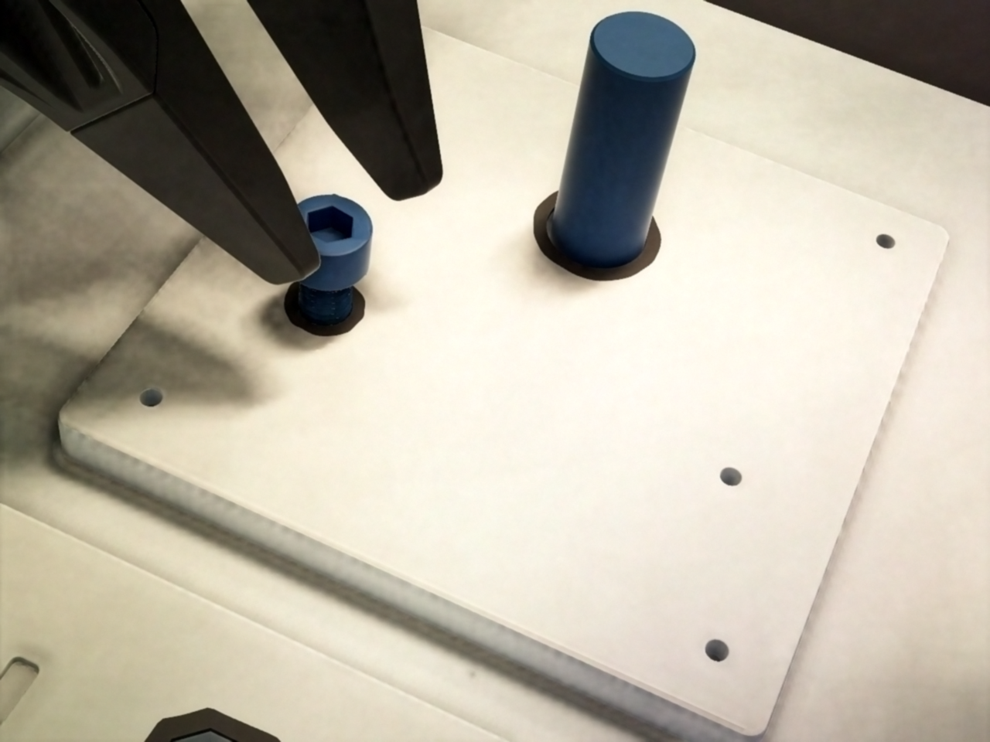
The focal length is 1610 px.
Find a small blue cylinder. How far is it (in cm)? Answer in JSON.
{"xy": [592, 208], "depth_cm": 25.8}
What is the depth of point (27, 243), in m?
0.267
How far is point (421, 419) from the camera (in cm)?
24.3
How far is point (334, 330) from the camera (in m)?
0.251
